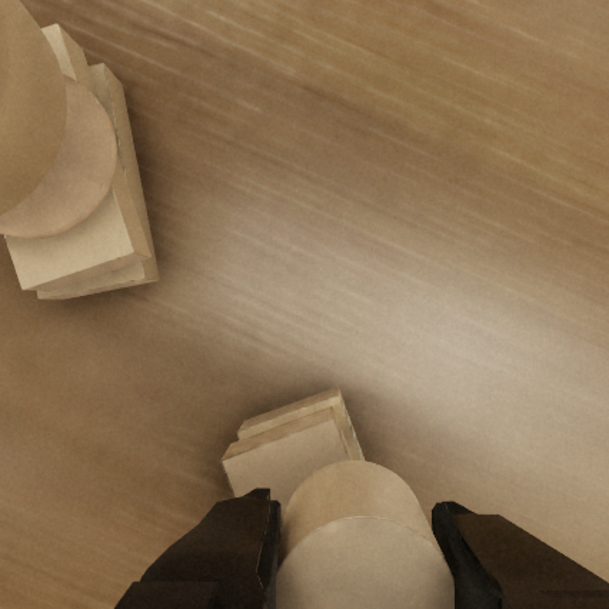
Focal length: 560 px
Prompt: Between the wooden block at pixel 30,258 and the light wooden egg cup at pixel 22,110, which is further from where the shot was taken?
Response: the wooden block

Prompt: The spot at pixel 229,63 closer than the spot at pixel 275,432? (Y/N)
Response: N

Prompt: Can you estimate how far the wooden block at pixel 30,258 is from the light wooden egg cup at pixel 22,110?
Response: about 5.9 cm

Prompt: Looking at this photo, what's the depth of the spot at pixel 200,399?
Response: about 16.8 cm

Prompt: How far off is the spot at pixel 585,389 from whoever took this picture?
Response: about 16.5 cm

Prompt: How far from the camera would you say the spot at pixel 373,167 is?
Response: about 16.6 cm

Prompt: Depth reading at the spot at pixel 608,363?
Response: about 16.5 cm

